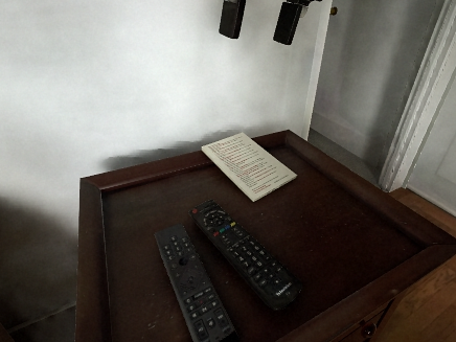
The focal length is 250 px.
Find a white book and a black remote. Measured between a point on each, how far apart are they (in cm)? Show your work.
White book: pixel (260, 174), depth ≈ 53.6 cm
Black remote: pixel (276, 287), depth ≈ 31.5 cm
Difference in the image plane ≈ 12.1 cm
Depth difference = 53.6 - 31.5 = 22.1 cm
Straight-line distance = sqrt(difference in the image plane^2 + depth difference^2) = sqrt(12.1^2 + 22.1^2) = 25.2 cm
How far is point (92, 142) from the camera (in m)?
0.579
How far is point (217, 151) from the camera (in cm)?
57.9
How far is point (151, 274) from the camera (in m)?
0.353
